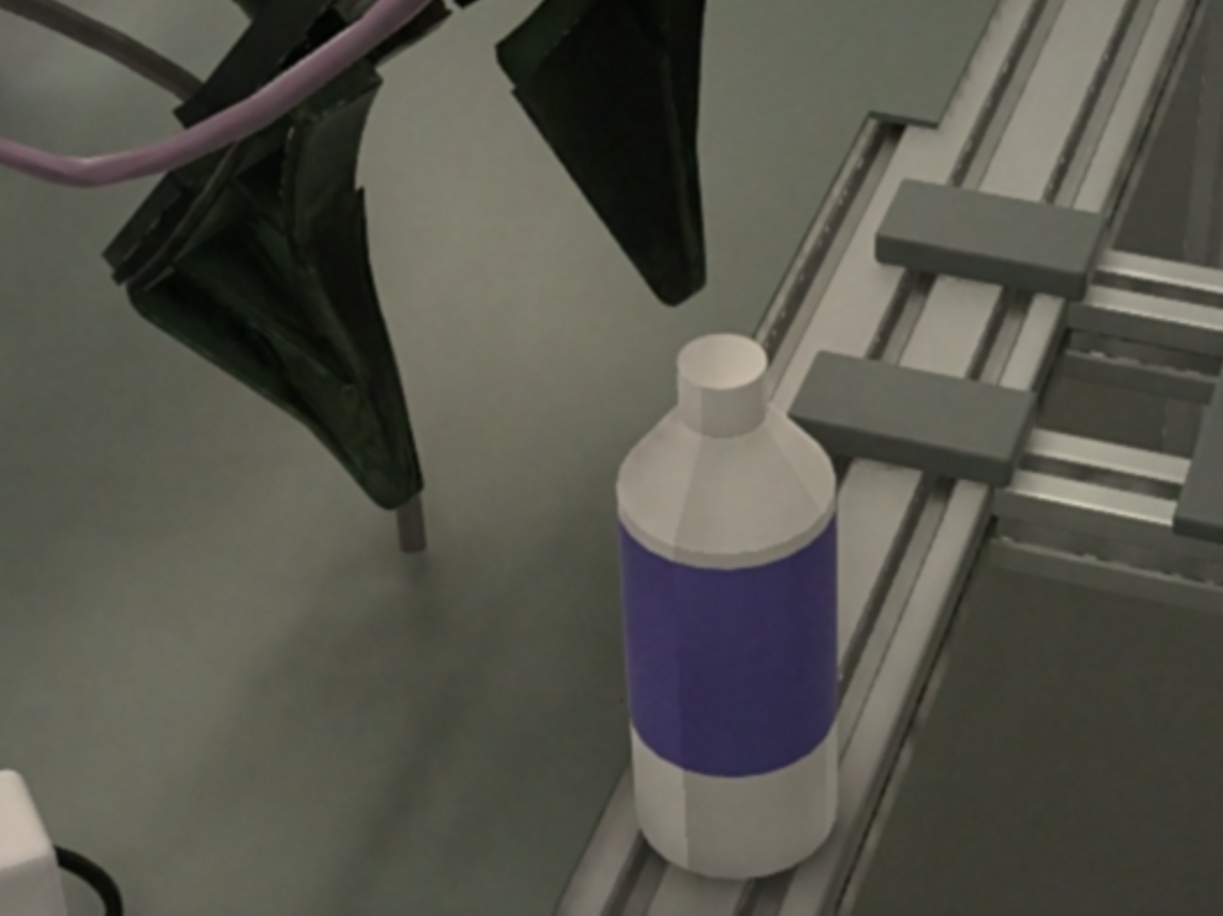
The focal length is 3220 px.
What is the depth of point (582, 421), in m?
0.913
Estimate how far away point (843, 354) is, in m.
0.939
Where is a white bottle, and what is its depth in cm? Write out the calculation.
Location: (744, 485)
Edge pixels: (623, 606), (837, 606)
Size in the image = 837 - 623 = 214 px
Actual size ≈ 4.9 cm
Depth = focal length × actual size / size in the image = 3220 × 4.9 / 214 = 73.7 cm
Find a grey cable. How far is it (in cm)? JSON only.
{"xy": [61, 21], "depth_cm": 76.3}
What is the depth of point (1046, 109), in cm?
103.7
